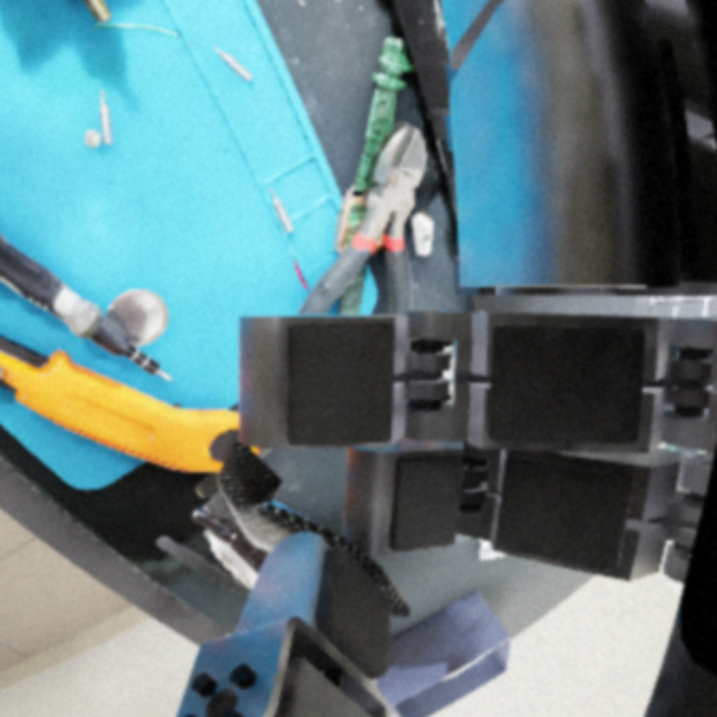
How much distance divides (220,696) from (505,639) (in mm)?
576

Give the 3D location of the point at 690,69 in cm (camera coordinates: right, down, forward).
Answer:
(5.2, -4.2, 7.2)

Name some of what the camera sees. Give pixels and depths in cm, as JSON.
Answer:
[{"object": "dark blue box", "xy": [415, 677], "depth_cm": 54.5}, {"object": "orange utility knife", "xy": [84, 409], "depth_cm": 24.1}]

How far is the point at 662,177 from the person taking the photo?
0.037m

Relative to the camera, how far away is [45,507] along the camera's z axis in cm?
40.7

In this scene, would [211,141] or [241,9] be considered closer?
[241,9]

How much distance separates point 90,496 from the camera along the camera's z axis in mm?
291

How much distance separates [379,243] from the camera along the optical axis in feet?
0.922

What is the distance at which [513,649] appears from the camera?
1.189 m

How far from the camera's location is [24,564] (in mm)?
1230

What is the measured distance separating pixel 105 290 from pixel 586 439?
0.204 meters

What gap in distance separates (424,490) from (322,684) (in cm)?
4.7

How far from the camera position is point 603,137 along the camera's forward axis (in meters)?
0.036

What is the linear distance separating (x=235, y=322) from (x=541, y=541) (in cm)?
19.4

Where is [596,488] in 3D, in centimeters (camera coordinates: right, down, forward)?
(4.9, 2.6, 11.1)

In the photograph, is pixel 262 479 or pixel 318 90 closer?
pixel 262 479

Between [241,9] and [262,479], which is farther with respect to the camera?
[241,9]

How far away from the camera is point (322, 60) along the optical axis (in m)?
0.228
